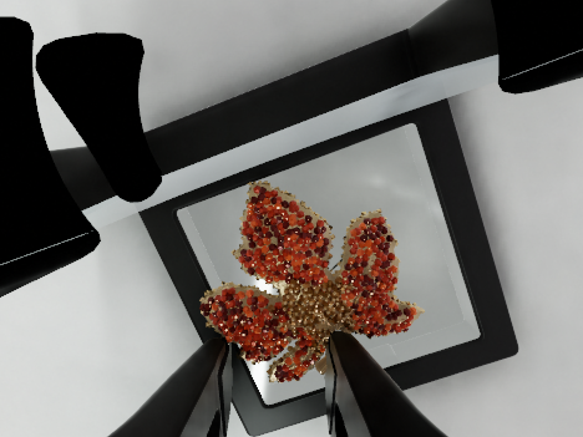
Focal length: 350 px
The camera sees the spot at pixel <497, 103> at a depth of 8.3 cm.
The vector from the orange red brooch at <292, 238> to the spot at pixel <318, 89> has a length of 2.9 cm.
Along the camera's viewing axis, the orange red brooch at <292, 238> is 7.1 cm out.
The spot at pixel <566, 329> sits 9.5 cm from the camera.
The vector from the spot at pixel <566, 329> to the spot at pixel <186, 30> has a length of 12.2 cm.
